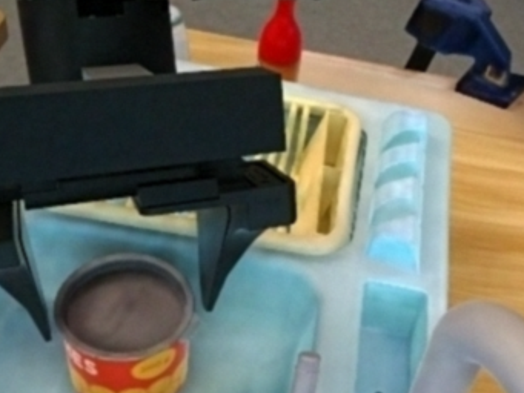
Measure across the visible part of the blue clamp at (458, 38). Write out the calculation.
Physical size ≈ 9.4 cm
Endpoints: (410, 17), (510, 62)
Size in the image = √((510 − 410)² + (62 − 17)²) = 110 px
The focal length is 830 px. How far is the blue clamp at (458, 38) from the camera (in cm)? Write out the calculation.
Distance from the camera = focal length × physical size ÷ size in the image = 830 × 9.4 ÷ 110 = 70.9 cm
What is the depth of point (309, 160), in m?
0.525
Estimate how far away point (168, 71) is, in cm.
32.5
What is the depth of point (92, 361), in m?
0.391
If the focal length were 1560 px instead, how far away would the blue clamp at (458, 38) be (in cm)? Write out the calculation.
Distance from the camera = focal length × physical size ÷ size in the image = 1560 × 9.4 ÷ 110 = 133.3 cm
